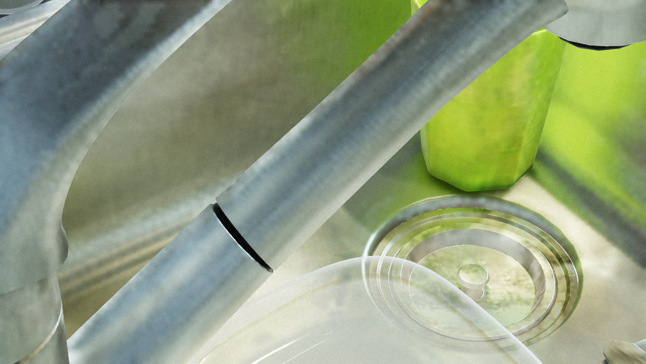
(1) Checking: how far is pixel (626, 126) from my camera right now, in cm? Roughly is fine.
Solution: ~71 cm.
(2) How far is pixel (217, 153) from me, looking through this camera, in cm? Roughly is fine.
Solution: ~70 cm.
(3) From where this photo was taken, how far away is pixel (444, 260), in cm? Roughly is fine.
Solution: ~71 cm.
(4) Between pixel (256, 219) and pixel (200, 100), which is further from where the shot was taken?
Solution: Pixel (200, 100).
